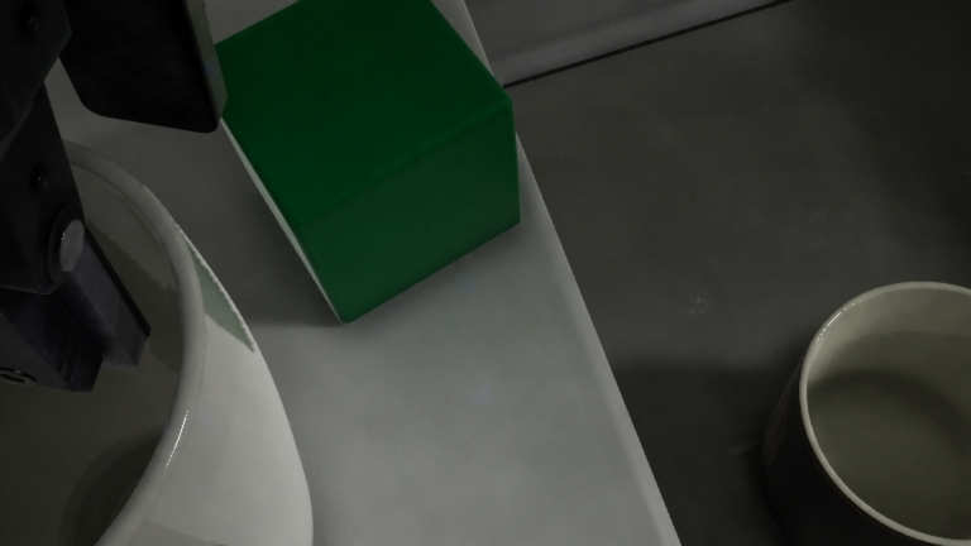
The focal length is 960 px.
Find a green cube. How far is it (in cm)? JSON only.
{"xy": [312, 125], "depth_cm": 18.8}
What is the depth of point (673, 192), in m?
0.459
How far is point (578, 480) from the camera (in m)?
0.203
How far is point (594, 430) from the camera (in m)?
0.207
